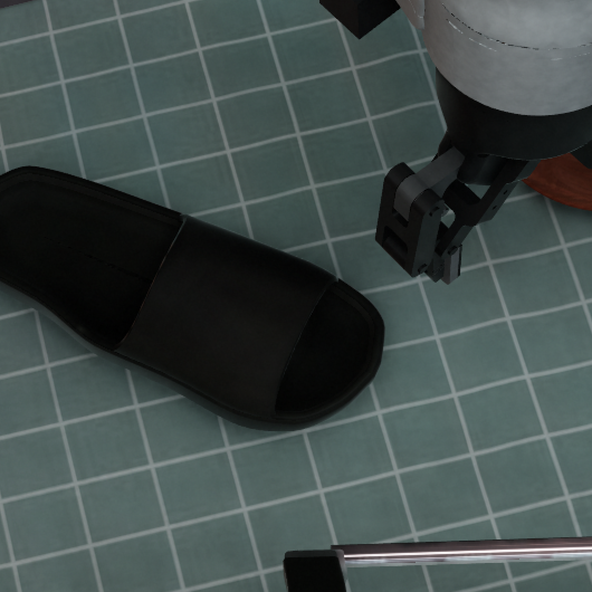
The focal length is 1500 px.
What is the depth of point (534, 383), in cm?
91.8
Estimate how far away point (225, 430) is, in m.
0.920
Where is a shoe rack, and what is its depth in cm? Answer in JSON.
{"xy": [306, 579], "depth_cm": 52.2}
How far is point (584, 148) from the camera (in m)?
0.717
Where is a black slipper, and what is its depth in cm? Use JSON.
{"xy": [159, 274], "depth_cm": 88.1}
